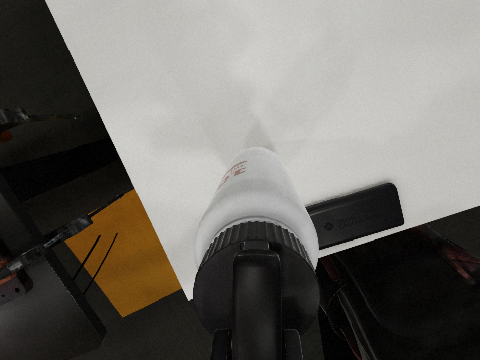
How far forward is the black rectangular slab at (x=364, y=220), measured from the fingertips along where the gripper points?

313 millimetres.

Checking alignment with the black rectangular slab at (x=364, y=220): does the arm go left or right?

Right.

